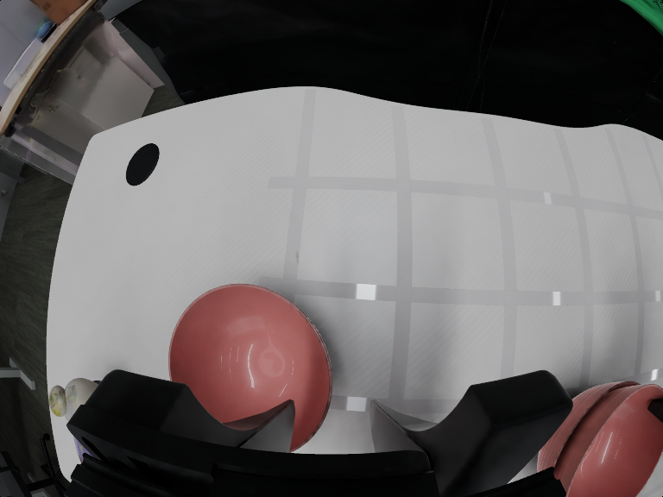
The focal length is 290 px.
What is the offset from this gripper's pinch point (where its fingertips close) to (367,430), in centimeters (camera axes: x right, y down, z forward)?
(2.7, 5.6, 5.1)

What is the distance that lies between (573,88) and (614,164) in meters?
0.439

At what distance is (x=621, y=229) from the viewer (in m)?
0.184

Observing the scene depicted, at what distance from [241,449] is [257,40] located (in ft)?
2.183

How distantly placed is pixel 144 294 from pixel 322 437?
0.720 ft

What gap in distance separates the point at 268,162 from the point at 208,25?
0.461m

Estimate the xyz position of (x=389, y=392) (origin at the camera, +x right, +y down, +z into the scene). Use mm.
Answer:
(44, 109, 195)

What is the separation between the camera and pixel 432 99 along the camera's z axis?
0.611 meters

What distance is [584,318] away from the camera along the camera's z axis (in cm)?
17.7

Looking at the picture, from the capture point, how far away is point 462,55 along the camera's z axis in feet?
1.494

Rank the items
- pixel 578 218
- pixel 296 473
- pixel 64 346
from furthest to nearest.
pixel 64 346
pixel 578 218
pixel 296 473

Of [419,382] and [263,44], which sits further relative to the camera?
[263,44]

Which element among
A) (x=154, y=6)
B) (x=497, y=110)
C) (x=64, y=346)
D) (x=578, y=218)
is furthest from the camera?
(x=497, y=110)

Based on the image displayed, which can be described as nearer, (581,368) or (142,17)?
(581,368)

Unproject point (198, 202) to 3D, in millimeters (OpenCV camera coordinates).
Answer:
(-133, -46, 261)

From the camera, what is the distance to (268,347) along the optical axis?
0.703 ft

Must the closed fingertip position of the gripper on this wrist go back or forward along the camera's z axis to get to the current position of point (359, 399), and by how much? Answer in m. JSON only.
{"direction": "forward", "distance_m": 0.058}

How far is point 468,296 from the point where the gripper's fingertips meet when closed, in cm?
13.2

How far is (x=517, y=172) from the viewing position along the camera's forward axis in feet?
0.713

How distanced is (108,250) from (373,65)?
604 mm

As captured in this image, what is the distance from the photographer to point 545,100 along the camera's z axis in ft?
1.632

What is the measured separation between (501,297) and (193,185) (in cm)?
30.5

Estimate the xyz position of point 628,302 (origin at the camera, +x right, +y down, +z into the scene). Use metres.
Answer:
(0.292, 0.053, 0.168)

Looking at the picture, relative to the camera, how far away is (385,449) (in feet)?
0.314

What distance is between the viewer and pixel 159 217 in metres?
0.267

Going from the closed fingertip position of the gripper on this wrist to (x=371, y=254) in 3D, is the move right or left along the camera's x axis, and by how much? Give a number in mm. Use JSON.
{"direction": "right", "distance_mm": 31}

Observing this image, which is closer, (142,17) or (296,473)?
(296,473)
